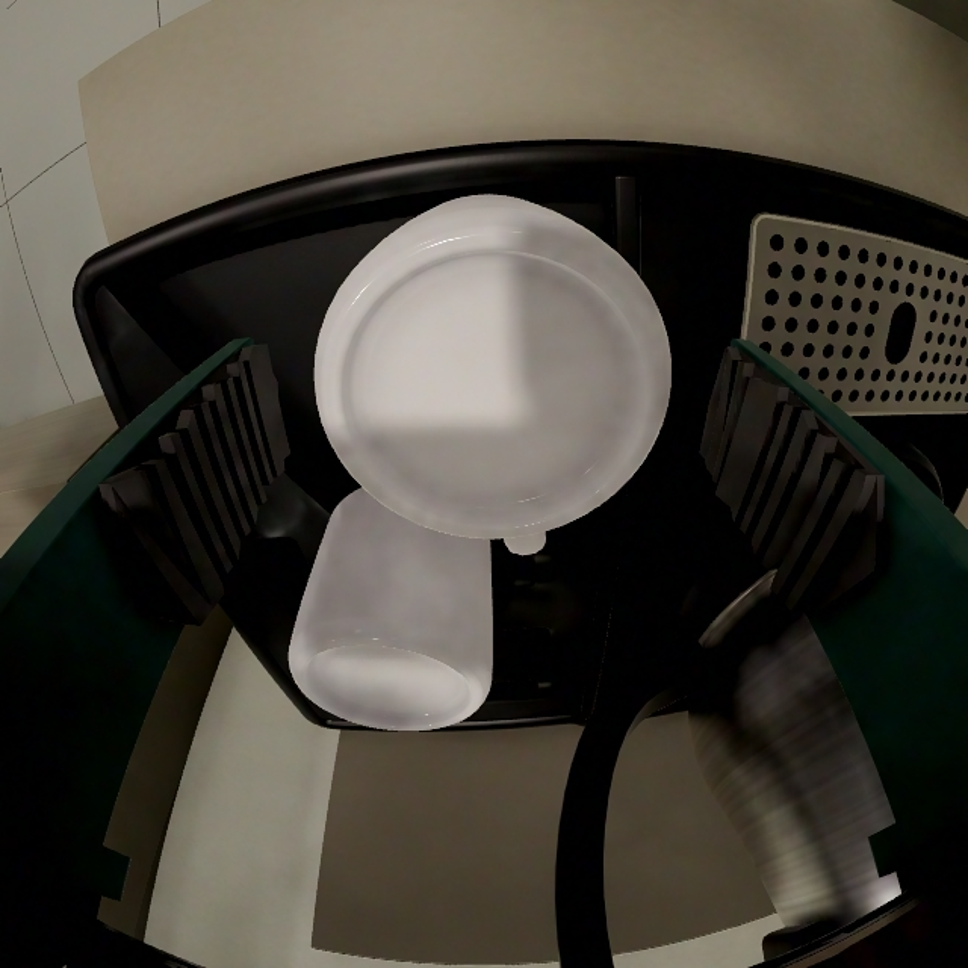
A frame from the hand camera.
approach-axis distance from the jaw tips to the steel drip grate near <815, 310>: 56 mm
point <145, 194> distance to camera: 119 mm
gripper tip distance to point <238, 696>: 430 mm
forward reach from fingertips to point <310, 359>: 84 mm
the steel drip grate near <815, 310> left/right of gripper: Right
